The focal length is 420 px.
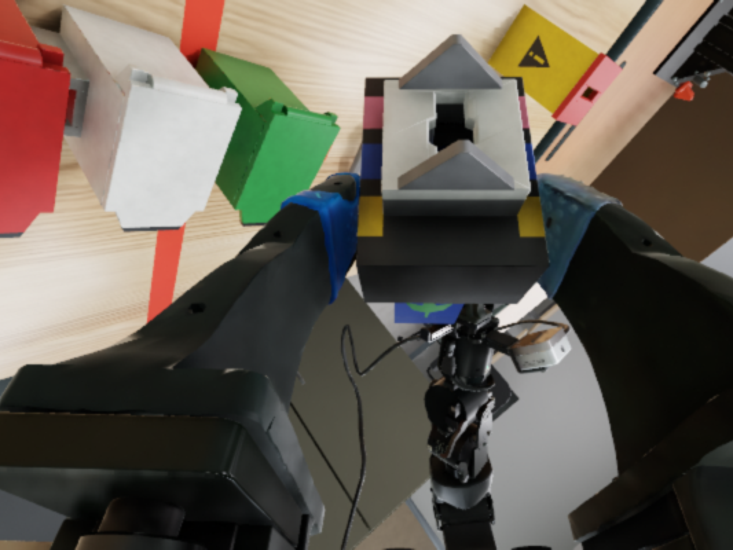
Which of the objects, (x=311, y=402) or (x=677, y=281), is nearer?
(x=677, y=281)

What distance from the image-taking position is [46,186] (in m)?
0.167

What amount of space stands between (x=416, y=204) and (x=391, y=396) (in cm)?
120.5

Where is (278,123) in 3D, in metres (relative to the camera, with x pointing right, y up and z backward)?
(-0.043, 0.076, -0.210)

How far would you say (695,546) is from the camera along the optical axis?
0.164ft

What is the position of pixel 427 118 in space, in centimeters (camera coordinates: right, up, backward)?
(1.4, 3.6, -9.6)

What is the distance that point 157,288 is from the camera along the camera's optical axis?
1.203 feet

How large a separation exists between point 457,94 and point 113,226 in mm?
275

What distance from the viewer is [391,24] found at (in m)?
0.303

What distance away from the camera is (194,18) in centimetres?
22.6

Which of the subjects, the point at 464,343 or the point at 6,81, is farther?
the point at 464,343

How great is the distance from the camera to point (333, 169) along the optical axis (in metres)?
0.388

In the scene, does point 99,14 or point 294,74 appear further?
point 294,74

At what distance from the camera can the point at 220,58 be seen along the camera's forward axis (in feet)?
0.789

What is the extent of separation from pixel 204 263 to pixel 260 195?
16.5 cm

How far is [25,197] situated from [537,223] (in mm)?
185

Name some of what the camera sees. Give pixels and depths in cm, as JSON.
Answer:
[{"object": "block", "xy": [472, 204], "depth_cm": 9.3}, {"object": "white container", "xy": [139, 132], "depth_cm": 17.3}]

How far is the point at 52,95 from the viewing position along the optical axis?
0.146m
